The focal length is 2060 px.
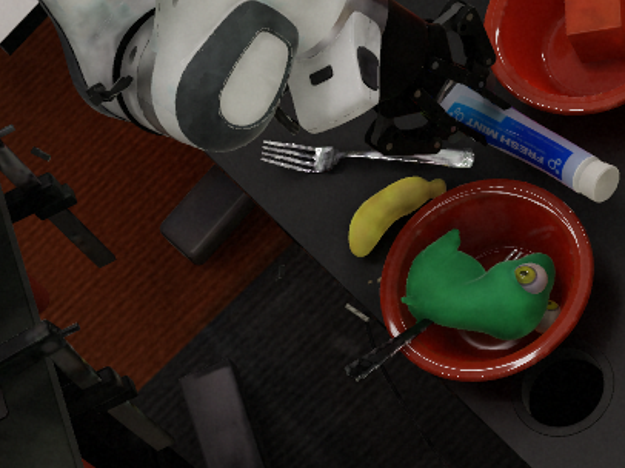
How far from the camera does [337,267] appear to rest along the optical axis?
5.759ft

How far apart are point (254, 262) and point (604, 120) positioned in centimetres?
98.3

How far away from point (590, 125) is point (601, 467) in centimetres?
30.5

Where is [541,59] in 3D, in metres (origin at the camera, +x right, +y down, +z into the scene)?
(0.197, -0.151, 1.772)

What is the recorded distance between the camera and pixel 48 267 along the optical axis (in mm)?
2754

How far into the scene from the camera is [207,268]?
2668mm

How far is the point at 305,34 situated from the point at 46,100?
4.678ft

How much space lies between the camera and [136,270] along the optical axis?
8.873 feet

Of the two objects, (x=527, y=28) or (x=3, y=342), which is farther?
(x=527, y=28)

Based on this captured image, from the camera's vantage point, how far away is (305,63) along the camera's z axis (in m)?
1.524

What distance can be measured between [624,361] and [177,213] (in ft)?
3.723

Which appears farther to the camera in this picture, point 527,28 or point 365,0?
point 527,28

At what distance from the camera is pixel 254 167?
1.828 metres

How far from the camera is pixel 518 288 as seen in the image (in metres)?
1.605

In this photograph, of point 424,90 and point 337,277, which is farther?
point 337,277

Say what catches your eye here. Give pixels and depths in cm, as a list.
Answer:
- green toy (510,296): 160.4 cm
- silver utensil (320,167): 180.1 cm
- orange block (599,39): 172.3 cm
- yellow banana (360,245): 173.0 cm

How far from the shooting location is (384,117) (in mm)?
1612

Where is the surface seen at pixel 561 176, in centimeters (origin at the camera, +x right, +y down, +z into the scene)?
(19.7, -4.6, 162.4)
